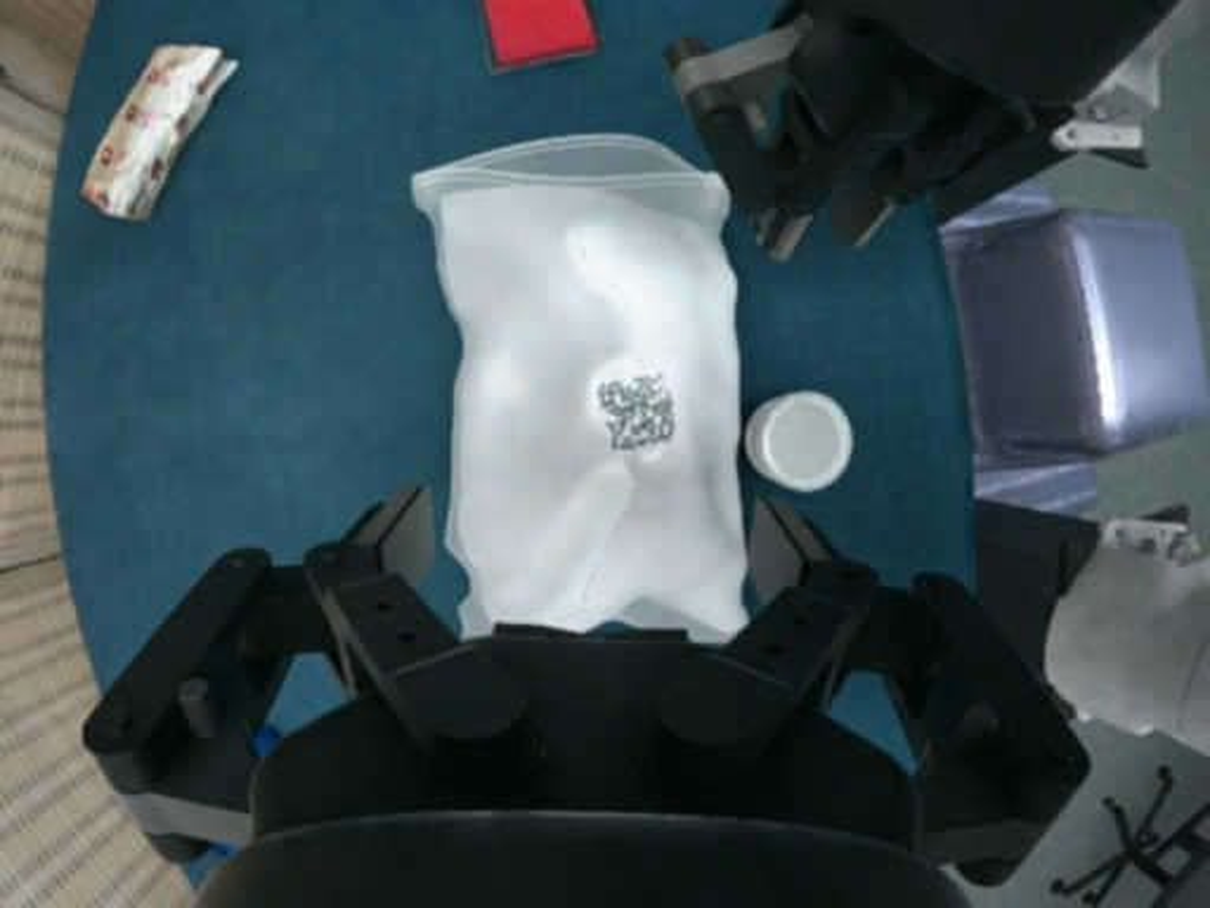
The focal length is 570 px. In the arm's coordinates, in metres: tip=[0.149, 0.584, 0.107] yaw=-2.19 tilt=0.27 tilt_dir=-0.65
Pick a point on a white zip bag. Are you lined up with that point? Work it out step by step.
White zip bag: pixel (530, 306)
Going straight down, the gripper lands at: (590, 484)
Gap right in the picture ~ -0.031 m
Gap up in the picture ~ 0.078 m
Picture right, in the arm's axes = (cos(yaw), sin(yaw)) = (cos(-2.19), sin(-2.19)) = (-0.580, -0.814)
Picture up, in the arm's axes = (-sin(yaw), cos(yaw)) = (0.814, -0.580)
Move = gap right * picture right + gap up * picture up = -0.031 * (-0.580, -0.814) + 0.078 * (0.814, -0.580) = (0.081, -0.020) m
Target = tip + move = (0.149, 0.584) + (0.081, -0.020) = (0.230, 0.564) m
Distance to move = sqrt(0.081**2 + (-0.020)**2) = 0.083 m
Lined up (within 0.02 m)? 0.083 >= 0.02, so no
